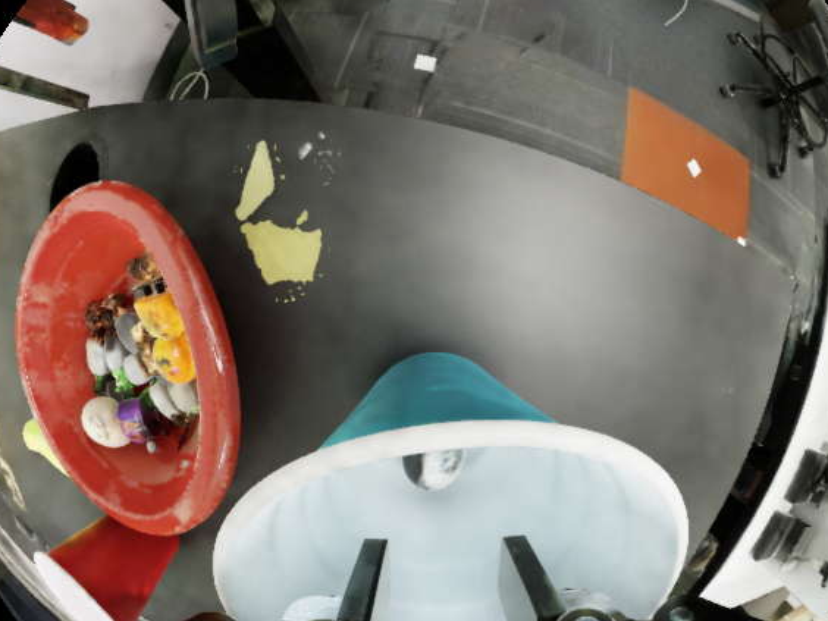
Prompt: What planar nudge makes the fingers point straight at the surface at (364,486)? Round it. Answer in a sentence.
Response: The offset is 0.03 meters to the left and 0.01 meters up.

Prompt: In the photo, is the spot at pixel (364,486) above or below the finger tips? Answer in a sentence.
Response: In the photo, the spot at pixel (364,486) is above the finger tips.

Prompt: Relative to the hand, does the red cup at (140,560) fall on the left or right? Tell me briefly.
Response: Confirmed: left.

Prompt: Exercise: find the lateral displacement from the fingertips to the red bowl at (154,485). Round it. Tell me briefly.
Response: Best guess: 0.15 meters to the left.

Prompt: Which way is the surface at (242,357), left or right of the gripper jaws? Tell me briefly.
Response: From what I can see, left.

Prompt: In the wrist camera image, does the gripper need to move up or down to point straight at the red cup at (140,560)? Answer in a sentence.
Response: Move the hand down.

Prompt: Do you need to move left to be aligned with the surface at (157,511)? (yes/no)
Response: yes

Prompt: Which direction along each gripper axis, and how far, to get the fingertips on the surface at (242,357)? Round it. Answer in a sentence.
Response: In the end effector's own frame, reaching the surface at (242,357) takes a move of 0.10 meters to the left, 0.06 meters up and 0.07 meters forward.

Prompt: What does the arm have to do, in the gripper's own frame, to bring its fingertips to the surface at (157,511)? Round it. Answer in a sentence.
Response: The hand-frame displacement from the fingertips to the surface at (157,511) is 0.13 meters to the left, 0.02 meters down and 0.03 meters forward.

